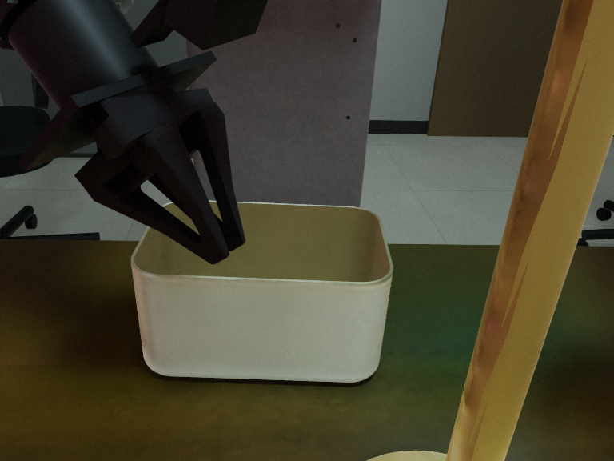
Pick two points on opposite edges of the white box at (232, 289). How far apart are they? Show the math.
True span ~ 15.9 cm
Endpoints: (134, 286), (389, 295)
Apparent span = sqrt((389 - 134)**2 + (295 - 286)**2) = 255 px
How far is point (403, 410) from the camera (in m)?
0.354
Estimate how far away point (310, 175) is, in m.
0.579
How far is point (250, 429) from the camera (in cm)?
33.5
